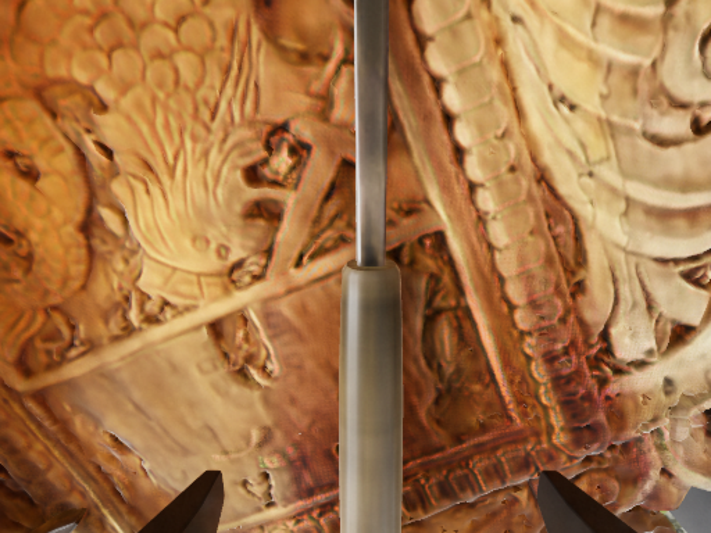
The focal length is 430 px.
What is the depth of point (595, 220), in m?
0.133
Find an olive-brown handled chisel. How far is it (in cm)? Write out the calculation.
Pixel: (364, 285)
Edge pixels: (344, 266), (398, 266)
Span in pixels = 398 - 344 = 54 px
Real span ≈ 1.6 cm
Depth = focal length * real span / span in pixels = 430 * 1.6 / 54 = 12.7 cm
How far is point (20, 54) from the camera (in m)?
0.115
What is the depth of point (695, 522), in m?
0.378
